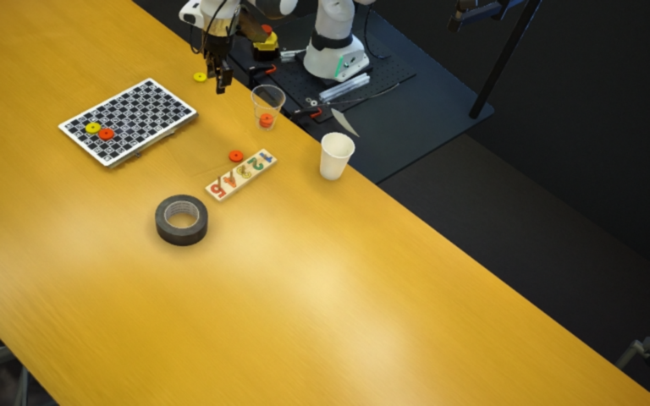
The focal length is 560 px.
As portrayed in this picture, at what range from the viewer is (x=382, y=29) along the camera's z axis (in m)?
2.06

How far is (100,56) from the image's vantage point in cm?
164.7

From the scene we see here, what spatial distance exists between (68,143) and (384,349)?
3.106 feet

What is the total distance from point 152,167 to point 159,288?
1.157ft

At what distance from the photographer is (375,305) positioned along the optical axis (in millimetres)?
1309

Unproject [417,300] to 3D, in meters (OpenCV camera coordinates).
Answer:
(0.222, 0.234, 1.338)

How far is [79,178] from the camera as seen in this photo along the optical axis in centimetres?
137.5

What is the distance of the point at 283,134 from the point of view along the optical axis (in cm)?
158.9

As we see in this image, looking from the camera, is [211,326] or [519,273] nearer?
[211,326]

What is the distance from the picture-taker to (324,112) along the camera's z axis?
1.74m

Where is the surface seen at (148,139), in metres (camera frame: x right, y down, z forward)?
(-0.462, -0.165, 1.461)

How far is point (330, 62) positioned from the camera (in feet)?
5.69

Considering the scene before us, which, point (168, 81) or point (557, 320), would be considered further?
point (557, 320)

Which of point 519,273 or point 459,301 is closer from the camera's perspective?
point 459,301

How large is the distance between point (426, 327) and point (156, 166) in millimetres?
785

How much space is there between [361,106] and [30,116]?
0.95 metres

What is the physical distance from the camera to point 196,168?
145.9 centimetres
